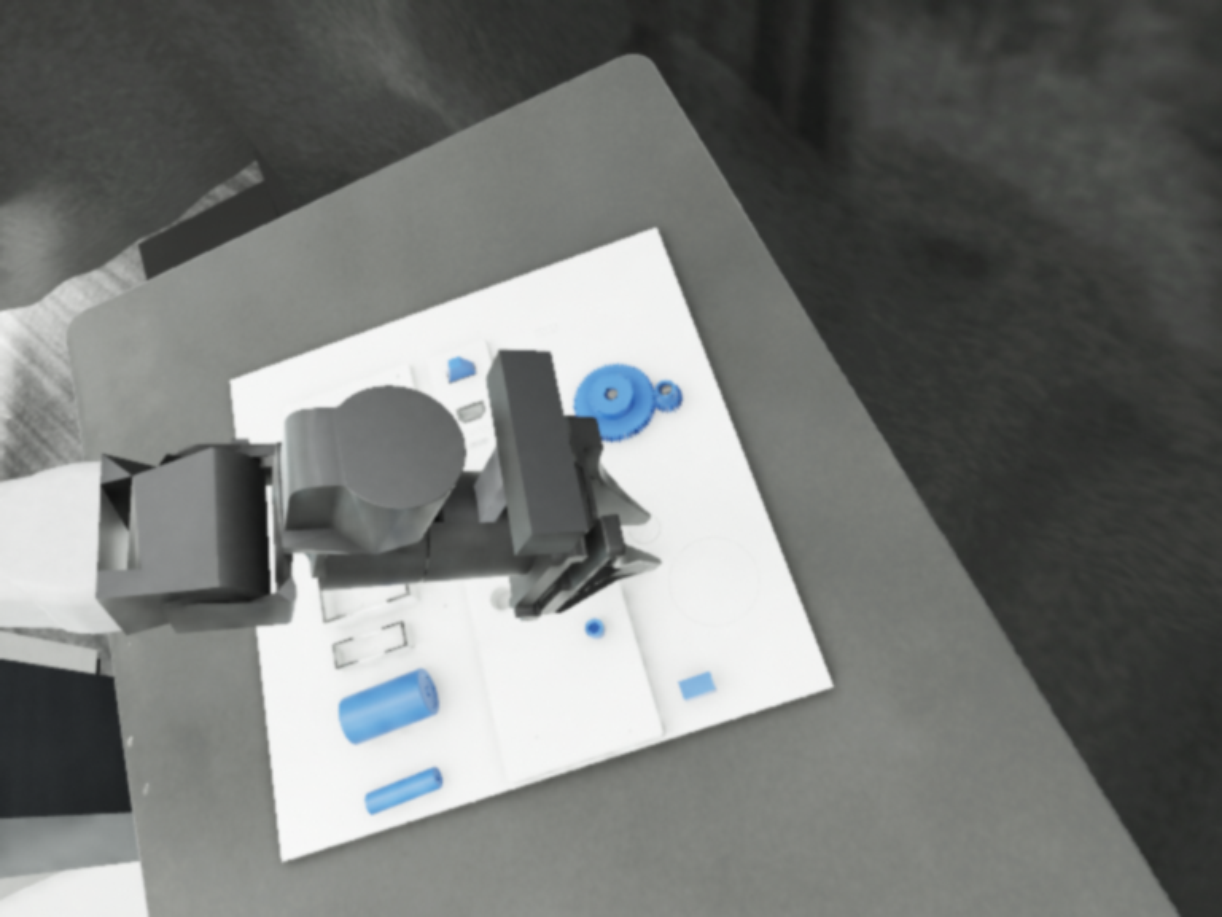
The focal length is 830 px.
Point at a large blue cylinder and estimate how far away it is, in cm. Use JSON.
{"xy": [360, 712], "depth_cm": 54.6}
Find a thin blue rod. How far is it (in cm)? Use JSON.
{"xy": [411, 790], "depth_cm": 54.1}
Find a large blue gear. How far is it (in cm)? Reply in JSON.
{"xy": [621, 378], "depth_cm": 61.5}
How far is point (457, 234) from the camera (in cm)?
72.6
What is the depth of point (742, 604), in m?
0.56
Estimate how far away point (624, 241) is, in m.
0.68
